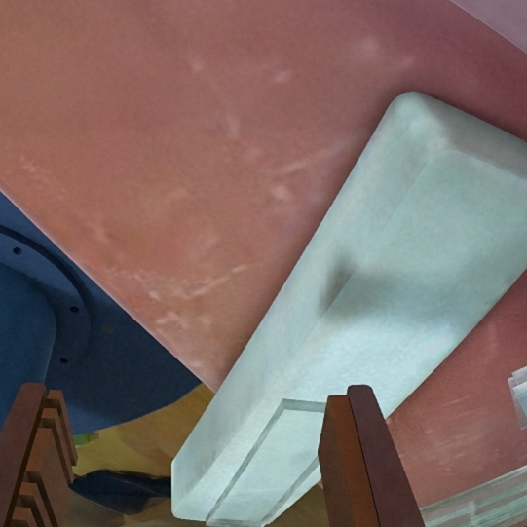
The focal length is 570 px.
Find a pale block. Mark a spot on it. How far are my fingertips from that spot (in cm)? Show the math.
Where the fingertips would meet: pixel (195, 425), depth ≈ 8.9 cm
Pale block: pixel (422, 204), depth ≈ 11.6 cm
Forward = object depth - fingertip depth = 11.6 - 8.9 = 2.7 cm
Right of the fingertips ≈ 4.8 cm
Down from the fingertips ≈ -3.9 cm
Distance = √(forward² + right² + down²) = √(2.7² + 4.8² + (-3.9)²) = 6.7 cm
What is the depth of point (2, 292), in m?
0.481
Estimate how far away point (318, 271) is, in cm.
14.8
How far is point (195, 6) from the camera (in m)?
0.114
